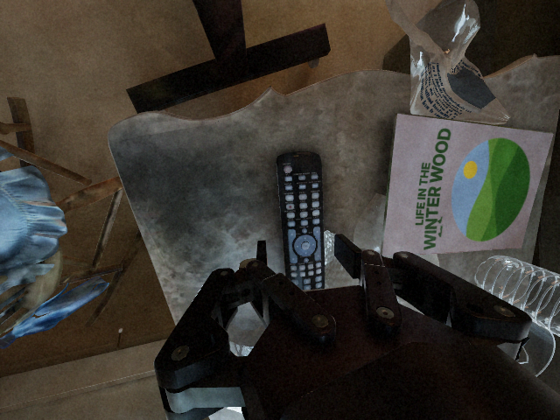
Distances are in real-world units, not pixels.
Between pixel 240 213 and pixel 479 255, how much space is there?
1.139 ft

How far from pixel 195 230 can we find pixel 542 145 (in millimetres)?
442

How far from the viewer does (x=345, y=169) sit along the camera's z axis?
0.22 metres

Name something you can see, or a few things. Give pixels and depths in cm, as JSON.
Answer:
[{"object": "black remote control", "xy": [304, 257], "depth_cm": 21.4}, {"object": "rocking chair", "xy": [31, 304], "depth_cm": 37.3}]

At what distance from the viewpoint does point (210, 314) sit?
81mm

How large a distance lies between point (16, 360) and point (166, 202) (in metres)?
1.36

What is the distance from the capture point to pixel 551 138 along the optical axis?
238mm

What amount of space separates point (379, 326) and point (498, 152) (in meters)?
0.30

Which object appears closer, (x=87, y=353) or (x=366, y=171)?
(x=366, y=171)

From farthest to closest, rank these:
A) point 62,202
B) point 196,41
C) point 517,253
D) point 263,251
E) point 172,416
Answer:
point 196,41, point 62,202, point 517,253, point 263,251, point 172,416

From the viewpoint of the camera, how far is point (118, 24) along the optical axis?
1.947ft

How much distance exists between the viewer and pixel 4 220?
0.29 meters

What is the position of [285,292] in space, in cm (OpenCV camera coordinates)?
(0.3, 3.7, 8.5)

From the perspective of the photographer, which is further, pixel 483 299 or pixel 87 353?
pixel 87 353

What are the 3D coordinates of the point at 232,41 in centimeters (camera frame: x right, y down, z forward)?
(-10.1, -35.6, 39.7)

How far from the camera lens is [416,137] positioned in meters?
0.20

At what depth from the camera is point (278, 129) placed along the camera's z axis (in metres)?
0.20

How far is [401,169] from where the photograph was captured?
0.20 metres
